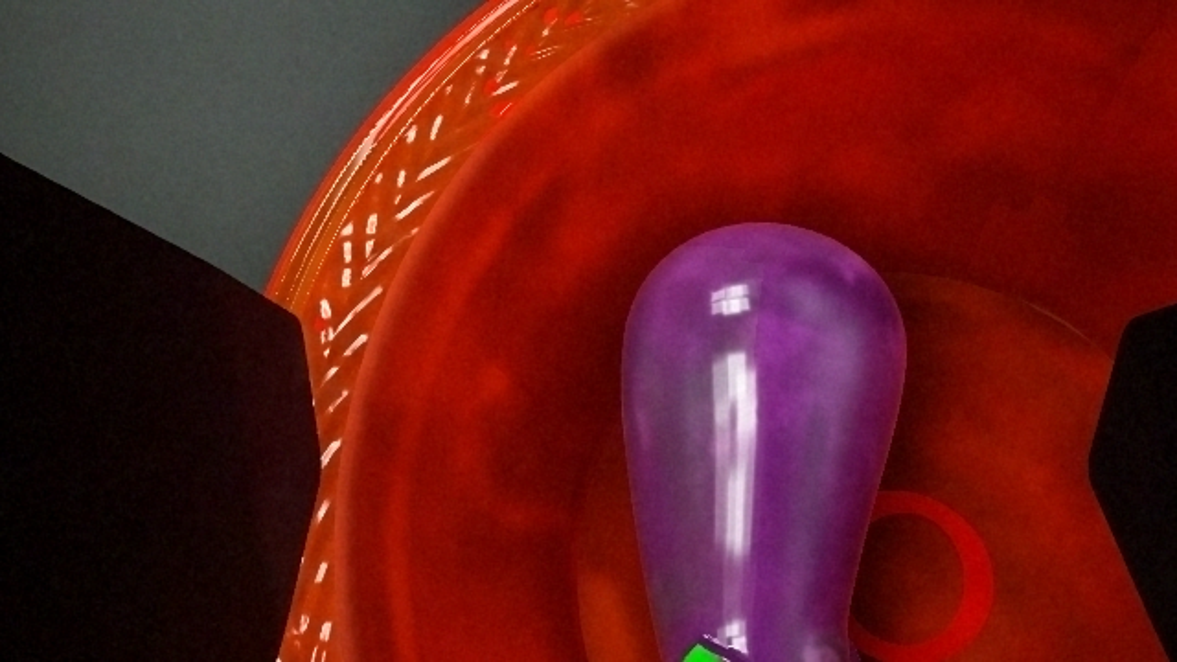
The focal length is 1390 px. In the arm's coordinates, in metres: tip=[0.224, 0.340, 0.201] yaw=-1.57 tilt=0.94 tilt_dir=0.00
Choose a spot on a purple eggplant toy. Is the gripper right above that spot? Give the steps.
Purple eggplant toy: pixel (734, 355)
Spot straight below the gripper: (633, 627)
Offset right in the image ≈ 0.011 m
Offset up in the image ≈ 0.029 m
Image right, in the arm's axes = (cos(yaw), sin(yaw)) = (cos(-1.57), sin(-1.57)) = (0.001, -1.000)
Image up, in the arm's axes = (-sin(yaw), cos(yaw)) = (1.000, 0.001)
Move = offset right × image right + offset up × image up = 0.011 × (0.001, -1.000) + 0.029 × (1.000, 0.001) = (0.029, -0.011) m
Target = tip + move = (0.224, 0.340) + (0.029, -0.011) = (0.253, 0.329) m
Length of the move = √(0.029² + (-0.011)²) = 0.031 m
Lined up (within 0.02 m)? 0.031 ≥ 0.02, so no
